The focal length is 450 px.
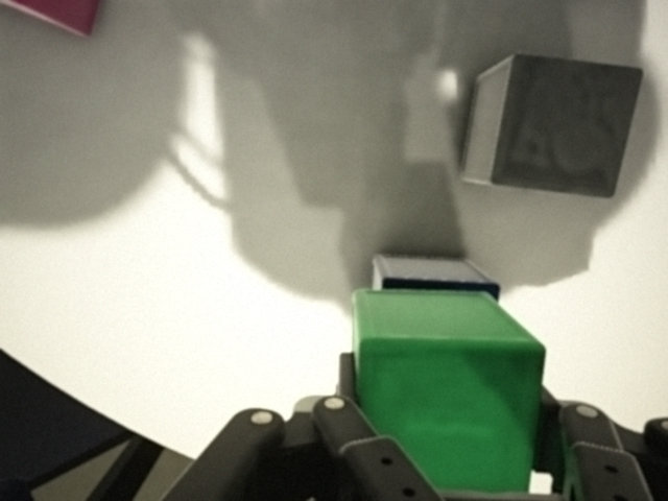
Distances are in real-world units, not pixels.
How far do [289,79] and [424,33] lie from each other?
0.234 ft

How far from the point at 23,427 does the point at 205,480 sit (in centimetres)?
91.1

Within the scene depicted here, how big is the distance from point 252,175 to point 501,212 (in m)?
0.135

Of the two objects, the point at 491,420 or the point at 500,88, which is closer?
the point at 491,420

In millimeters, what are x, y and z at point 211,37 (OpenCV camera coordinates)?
(-62, -108, 229)

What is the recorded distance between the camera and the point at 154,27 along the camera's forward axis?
0.228m

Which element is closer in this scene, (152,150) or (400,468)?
(400,468)

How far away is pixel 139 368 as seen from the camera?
0.867 ft

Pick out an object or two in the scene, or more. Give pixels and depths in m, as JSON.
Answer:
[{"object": "grey block", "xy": [569, 129], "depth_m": 0.185}]

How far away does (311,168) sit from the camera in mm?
241

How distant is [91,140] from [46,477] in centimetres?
85.3

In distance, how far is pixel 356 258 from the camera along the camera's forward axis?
0.819 ft

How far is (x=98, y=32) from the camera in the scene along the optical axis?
229mm

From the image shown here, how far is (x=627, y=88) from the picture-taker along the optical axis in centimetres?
18.1

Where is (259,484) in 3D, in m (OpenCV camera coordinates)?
(-0.018, 0.056, 0.108)

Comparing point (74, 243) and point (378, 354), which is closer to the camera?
point (378, 354)

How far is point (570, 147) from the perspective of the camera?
0.186 metres

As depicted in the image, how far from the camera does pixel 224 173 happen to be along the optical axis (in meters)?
0.242
